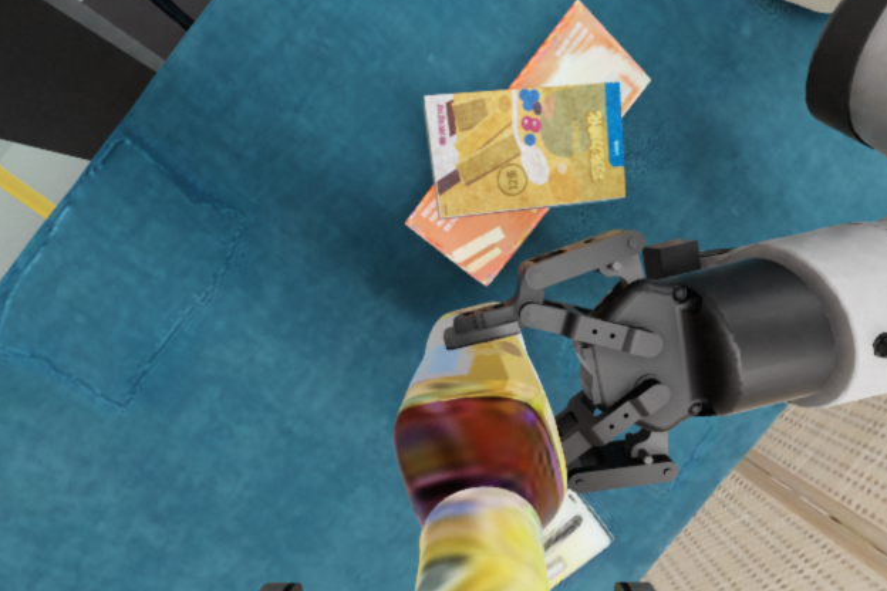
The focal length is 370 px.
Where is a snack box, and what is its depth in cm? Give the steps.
Position in the image: (530, 127)
Opposite edges: (430, 158), (622, 140)
Apparent span = √((622 − 430)² + (158 − 140)²) = 193 px
Physical span ≈ 15.2 cm
Depth = focal length × physical span ÷ apparent span = 370 × 15.2 ÷ 193 = 29.1 cm
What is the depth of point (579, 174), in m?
0.292
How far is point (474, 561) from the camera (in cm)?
8.2
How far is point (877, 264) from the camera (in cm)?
16.1
